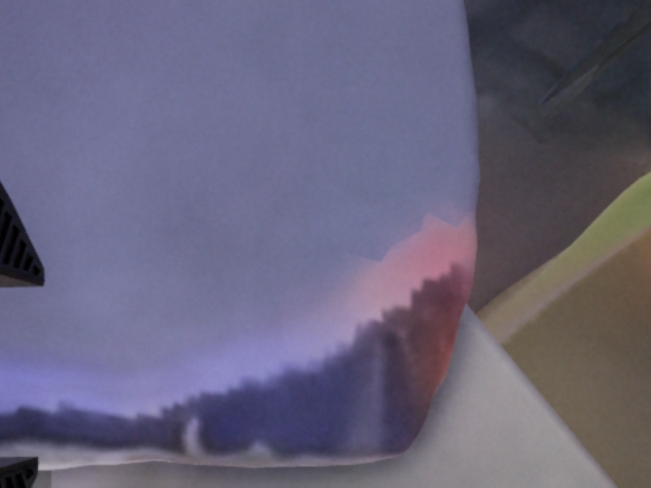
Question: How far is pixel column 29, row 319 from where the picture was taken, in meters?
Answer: Its depth is about 0.246 meters.

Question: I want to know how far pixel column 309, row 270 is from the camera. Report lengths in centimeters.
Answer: 26.3 centimeters from the camera.

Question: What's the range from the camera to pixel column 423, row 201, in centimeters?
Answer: 28.0 centimeters from the camera.

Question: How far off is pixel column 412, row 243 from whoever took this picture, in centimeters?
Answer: Somewhere near 27.4 centimeters.

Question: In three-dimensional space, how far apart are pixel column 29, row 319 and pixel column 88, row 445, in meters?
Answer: approx 0.040 meters

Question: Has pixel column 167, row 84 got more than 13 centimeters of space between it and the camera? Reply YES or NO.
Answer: YES

